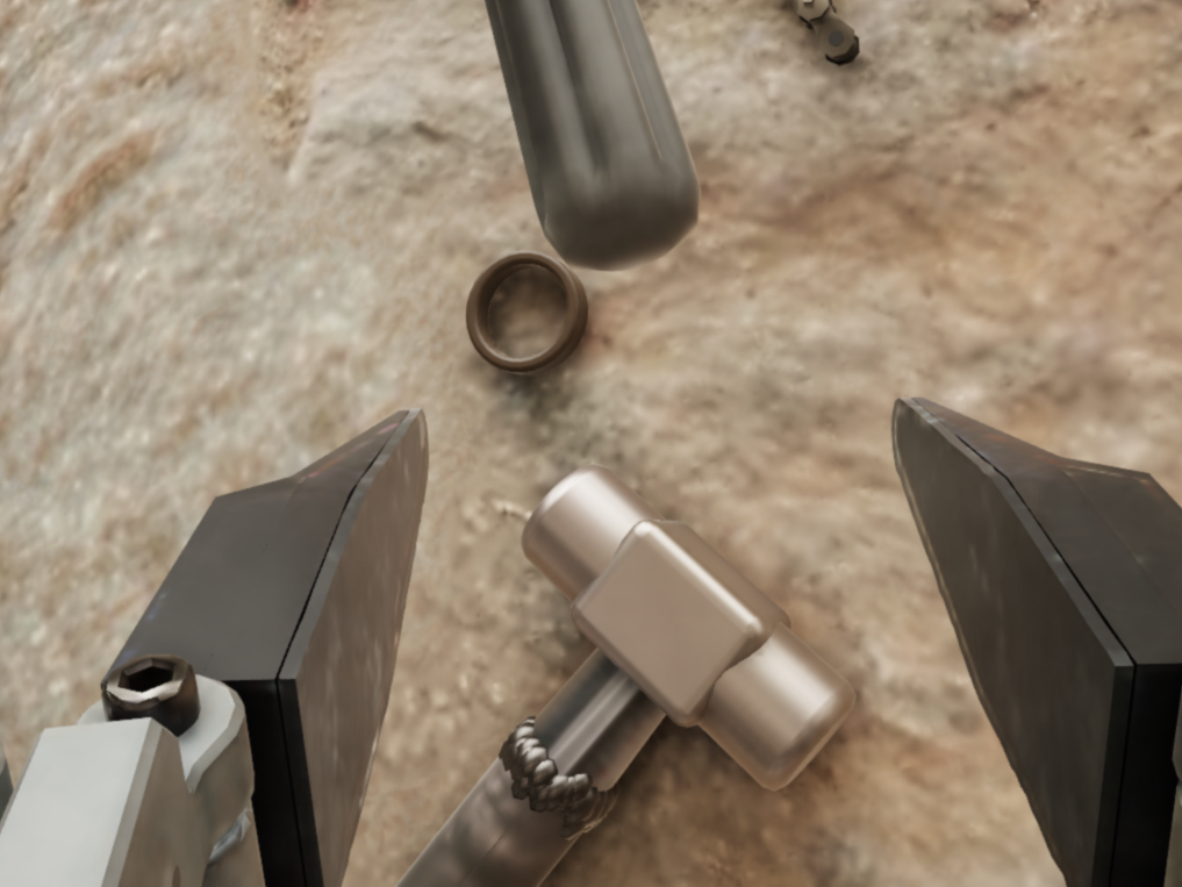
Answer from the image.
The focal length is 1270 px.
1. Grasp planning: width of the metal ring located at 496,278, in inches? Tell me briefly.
The metal ring located at 496,278 is roughly 1.3 in across.
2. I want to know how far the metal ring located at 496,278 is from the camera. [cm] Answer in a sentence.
The metal ring located at 496,278 appears at a camera distance of 33.1 cm.
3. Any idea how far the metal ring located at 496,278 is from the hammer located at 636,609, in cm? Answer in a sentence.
In the real scene, the metal ring located at 496,278 and the hammer located at 636,609 are separated by 9.8 cm, point to point.
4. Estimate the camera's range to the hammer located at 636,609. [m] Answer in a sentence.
The distance between the lens and the hammer located at 636,609 is 0.276 m.
